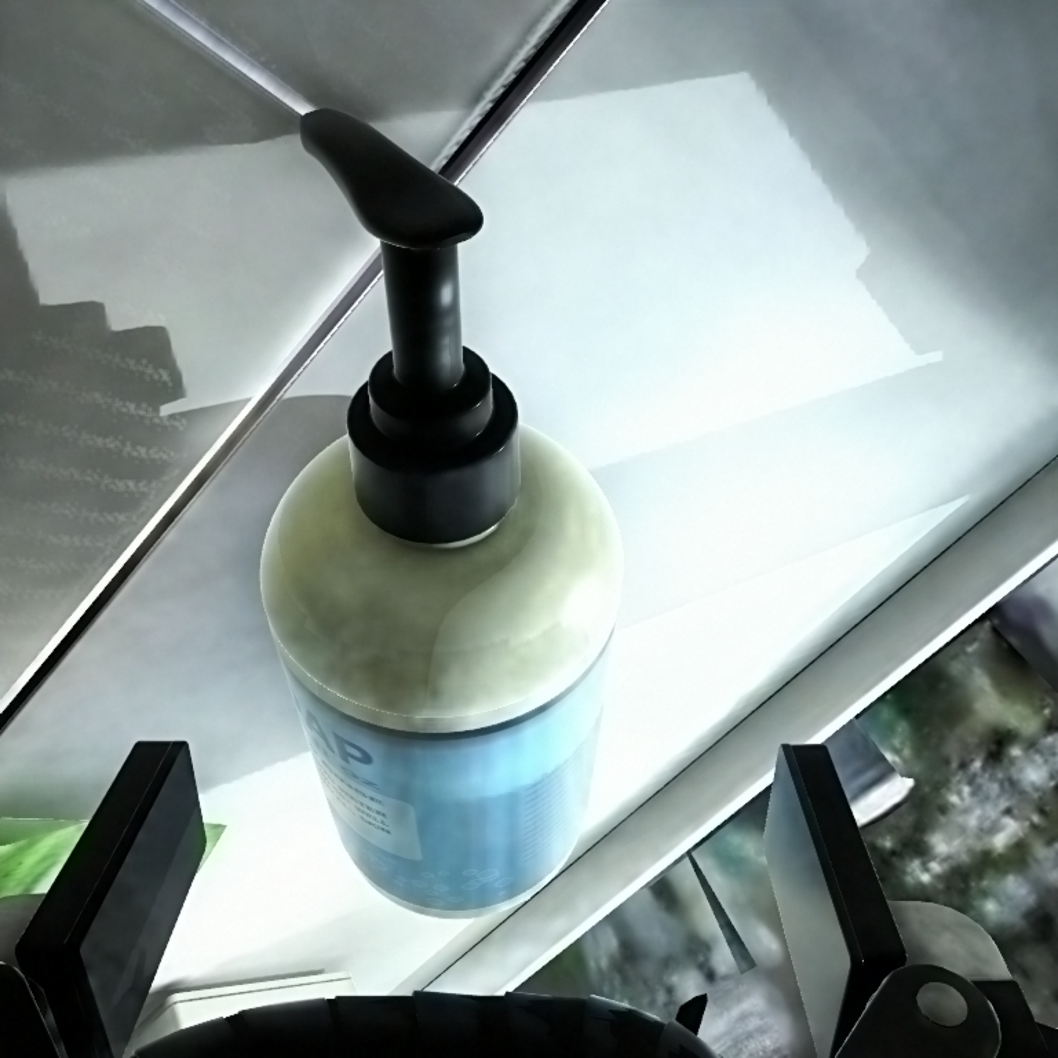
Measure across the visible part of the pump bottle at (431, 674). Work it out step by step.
Actual size: about 5.8 cm
Endpoints: (289, 685), (610, 662)
Size in pixels = sqrt((610 - 289)^2 + (685 - 662)^2) = 322 px
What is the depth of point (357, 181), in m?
0.130
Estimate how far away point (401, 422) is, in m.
0.145
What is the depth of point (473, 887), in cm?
22.2
